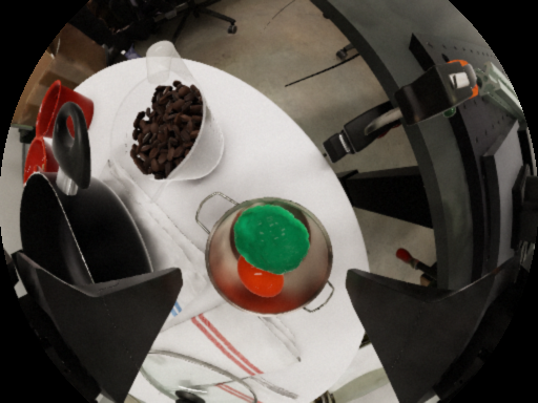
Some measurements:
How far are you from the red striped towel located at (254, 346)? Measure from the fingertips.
Around 190 mm.

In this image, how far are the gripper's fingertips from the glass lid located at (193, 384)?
Around 296 mm.

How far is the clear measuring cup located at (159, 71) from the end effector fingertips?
Around 153 mm.

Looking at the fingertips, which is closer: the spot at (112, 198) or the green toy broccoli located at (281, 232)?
The green toy broccoli located at (281, 232).

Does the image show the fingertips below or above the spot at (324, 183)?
Below.

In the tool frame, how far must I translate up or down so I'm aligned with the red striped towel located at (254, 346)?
Down by 163 mm.

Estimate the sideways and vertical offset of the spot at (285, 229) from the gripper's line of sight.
Right by 13 mm and up by 21 mm.

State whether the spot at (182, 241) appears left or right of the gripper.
Left.

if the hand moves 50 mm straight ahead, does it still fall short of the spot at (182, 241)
Yep.

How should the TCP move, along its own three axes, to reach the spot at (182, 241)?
Left by 95 mm, down by 13 mm and forward by 103 mm.

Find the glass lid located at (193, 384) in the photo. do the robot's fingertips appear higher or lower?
Higher.

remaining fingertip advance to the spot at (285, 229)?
Around 30 mm.

